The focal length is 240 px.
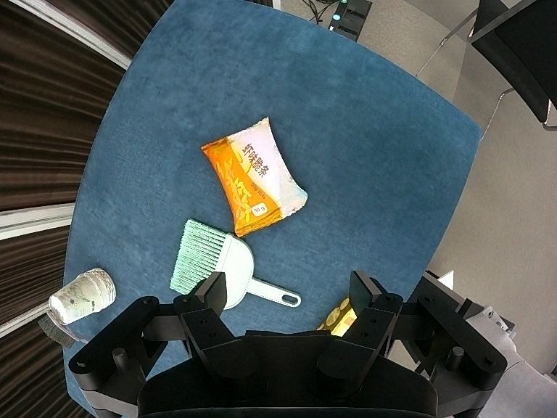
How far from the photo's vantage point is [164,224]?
0.33 meters

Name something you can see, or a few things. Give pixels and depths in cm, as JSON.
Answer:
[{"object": "grey brush", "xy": [56, 332], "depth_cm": 22.7}]

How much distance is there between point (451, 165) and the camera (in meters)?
0.30

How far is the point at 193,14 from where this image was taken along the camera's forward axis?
0.965ft

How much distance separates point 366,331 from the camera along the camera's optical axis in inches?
2.66

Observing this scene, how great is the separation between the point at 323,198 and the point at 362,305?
21.3cm

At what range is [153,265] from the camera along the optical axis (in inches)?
13.41

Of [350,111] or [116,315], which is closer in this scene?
[350,111]

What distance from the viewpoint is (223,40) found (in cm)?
29.9

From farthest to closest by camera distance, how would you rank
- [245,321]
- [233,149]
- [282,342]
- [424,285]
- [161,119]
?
[424,285] → [245,321] → [161,119] → [233,149] → [282,342]

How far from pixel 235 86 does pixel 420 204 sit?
0.31 metres

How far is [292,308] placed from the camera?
33.6 centimetres

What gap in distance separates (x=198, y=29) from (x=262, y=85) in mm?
155

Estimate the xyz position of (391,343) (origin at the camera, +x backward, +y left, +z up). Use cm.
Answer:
(-9.0, -5.1, -6.1)

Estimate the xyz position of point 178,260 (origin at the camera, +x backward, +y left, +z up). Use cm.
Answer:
(-32.6, 14.3, -7.3)

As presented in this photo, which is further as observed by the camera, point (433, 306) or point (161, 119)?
point (161, 119)

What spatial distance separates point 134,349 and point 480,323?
1.577 feet

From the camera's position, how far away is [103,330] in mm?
67
